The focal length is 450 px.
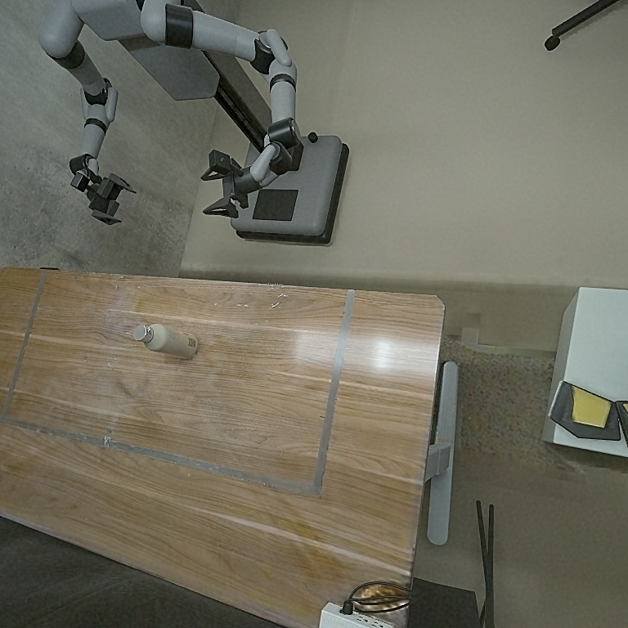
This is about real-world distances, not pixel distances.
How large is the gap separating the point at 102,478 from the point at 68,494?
0.12 m

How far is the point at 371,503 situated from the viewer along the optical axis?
93.5 cm

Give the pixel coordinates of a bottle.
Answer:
[163, 336]

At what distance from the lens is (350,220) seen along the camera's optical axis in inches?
82.54

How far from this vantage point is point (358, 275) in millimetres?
2016

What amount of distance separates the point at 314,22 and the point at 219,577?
263.7 centimetres

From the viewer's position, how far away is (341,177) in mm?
2066

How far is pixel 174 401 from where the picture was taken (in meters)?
1.17

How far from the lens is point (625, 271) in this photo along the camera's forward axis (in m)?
1.64

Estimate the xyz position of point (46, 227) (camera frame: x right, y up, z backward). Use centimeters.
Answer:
(-100.4, 32.3, -168.8)

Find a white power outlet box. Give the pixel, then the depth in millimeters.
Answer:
(342, 616), 862 millimeters

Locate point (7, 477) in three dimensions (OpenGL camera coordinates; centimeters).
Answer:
(-89.0, -47.6, -130.9)

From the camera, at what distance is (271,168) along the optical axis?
1.02 meters

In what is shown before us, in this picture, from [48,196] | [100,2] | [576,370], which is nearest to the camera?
[100,2]

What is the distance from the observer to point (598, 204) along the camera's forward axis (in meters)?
1.73

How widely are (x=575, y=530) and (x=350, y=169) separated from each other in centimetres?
171.2

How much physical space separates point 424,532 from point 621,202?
1446 mm

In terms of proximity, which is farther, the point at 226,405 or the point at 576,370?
the point at 576,370
